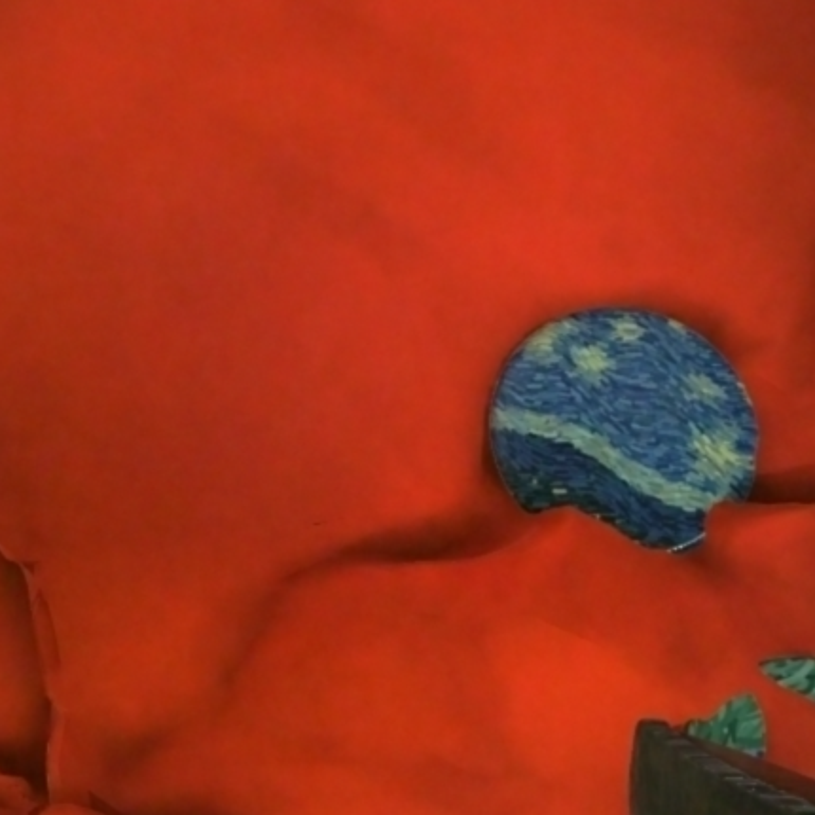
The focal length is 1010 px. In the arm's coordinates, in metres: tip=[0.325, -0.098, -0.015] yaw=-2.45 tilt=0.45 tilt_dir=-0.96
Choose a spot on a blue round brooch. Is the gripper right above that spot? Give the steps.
Blue round brooch: at (622, 417)
Going straight down, the gripper lands at: (270, 730)
Gap right in the image ≈ 0.057 m
Gap up in the image ≈ 0.048 m
Image right, in the arm's axes = (cos(yaw), sin(yaw)) = (cos(-2.45), sin(-2.45)) = (-0.770, -0.638)
Image up, in the arm's axes = (-sin(yaw), cos(yaw)) = (0.638, -0.770)
Move = gap right * image right + gap up * image up = 0.057 * (-0.770, -0.638) + 0.048 * (0.638, -0.770) = (-0.013, -0.073) m
New position = tip + move = (0.325, -0.098) + (-0.013, -0.073) = (0.312, -0.171) m
Length of the move = sqrt((-0.013)^2 + (-0.073)^2) = 0.074 m
Lined up (within 0.02 m)? 0.074 >= 0.02, so no
